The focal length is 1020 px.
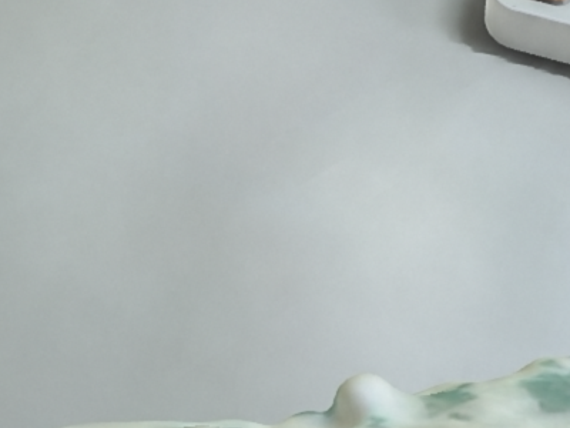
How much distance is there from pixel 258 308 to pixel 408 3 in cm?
17.9

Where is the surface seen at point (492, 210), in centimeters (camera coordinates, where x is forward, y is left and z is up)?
(46.1, -9.5, 0.2)

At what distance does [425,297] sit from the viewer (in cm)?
44.7

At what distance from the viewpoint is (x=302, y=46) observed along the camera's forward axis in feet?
1.688

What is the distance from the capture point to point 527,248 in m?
0.450

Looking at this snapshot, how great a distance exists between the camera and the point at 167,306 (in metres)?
0.462

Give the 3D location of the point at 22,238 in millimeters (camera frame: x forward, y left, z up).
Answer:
(486, 119, -11)

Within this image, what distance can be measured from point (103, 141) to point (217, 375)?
0.133 m

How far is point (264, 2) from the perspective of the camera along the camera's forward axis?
0.530 meters

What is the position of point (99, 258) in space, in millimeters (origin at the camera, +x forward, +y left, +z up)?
(477, 83, -20)

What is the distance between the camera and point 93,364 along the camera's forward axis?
45.4 centimetres

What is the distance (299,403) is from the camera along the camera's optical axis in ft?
1.424

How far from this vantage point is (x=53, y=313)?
1.534ft

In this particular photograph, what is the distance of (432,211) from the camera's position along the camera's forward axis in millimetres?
465
